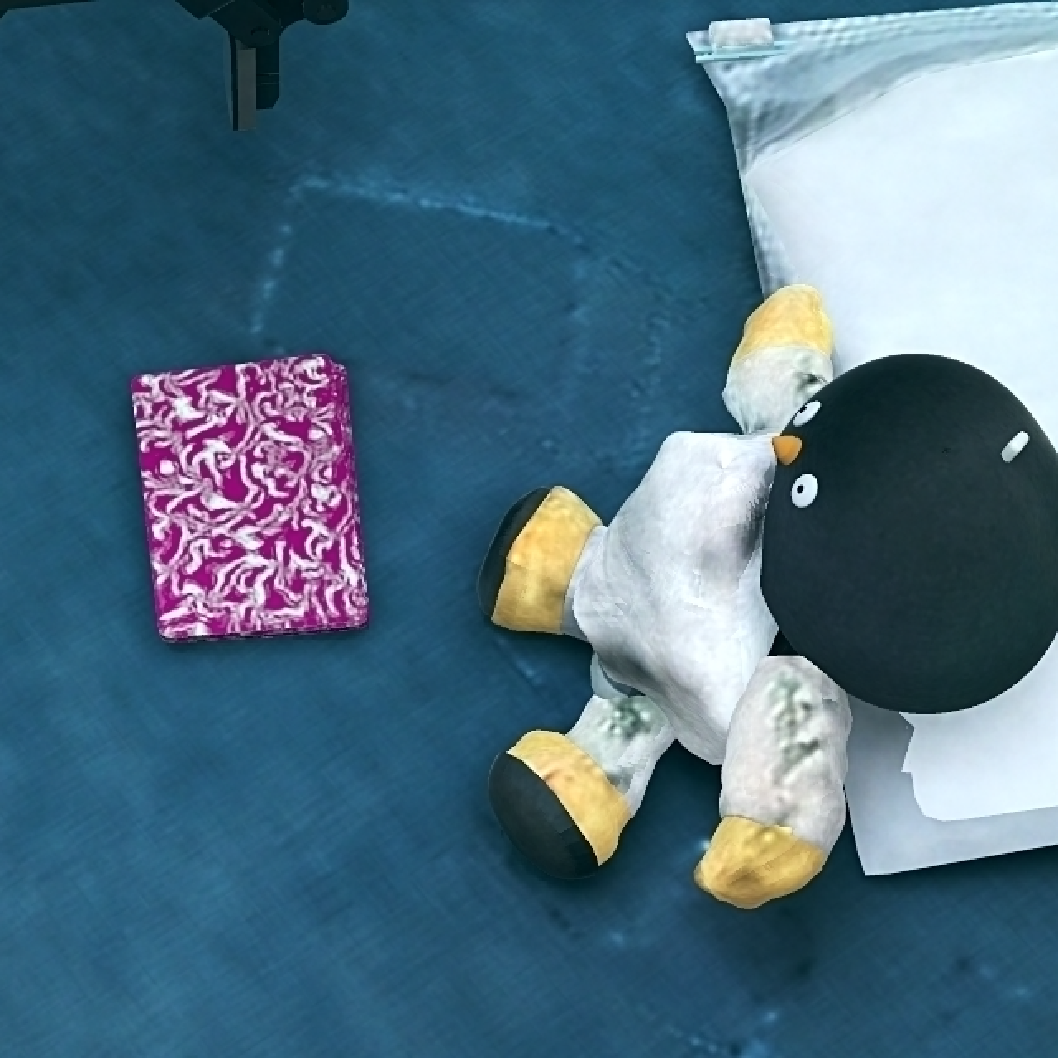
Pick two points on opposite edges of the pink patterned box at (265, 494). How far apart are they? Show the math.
Actual span ≈ 5.7 cm
Edges: (145, 508), (348, 486)
Apparent span = √((348 − 145)² + (508 − 486)²) = 204 px
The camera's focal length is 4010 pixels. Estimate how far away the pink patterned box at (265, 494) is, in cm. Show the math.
Distance = focal length × actual span / apparent span = 4010 × 5.7 / 204 = 112.0 cm
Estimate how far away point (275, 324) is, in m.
1.150
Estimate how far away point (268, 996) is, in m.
1.037
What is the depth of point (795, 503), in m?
0.982
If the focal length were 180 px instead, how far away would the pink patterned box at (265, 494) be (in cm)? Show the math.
Distance = focal length × actual span / apparent span = 180 × 5.7 / 204 = 5.0 cm
